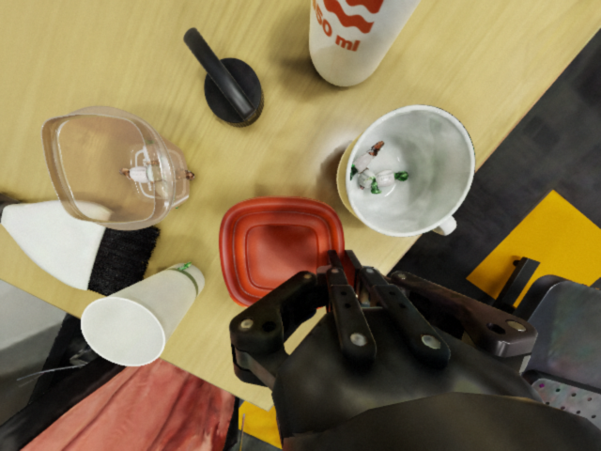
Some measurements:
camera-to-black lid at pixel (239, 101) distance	18.6cm
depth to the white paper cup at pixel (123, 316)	23.3cm
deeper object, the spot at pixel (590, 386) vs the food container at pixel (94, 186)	The spot at pixel (590, 386)
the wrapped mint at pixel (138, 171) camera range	24.5cm
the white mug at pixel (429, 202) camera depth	21.4cm
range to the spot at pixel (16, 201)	26.2cm
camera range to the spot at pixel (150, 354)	21.3cm
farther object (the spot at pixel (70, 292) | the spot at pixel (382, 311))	The spot at pixel (70, 292)
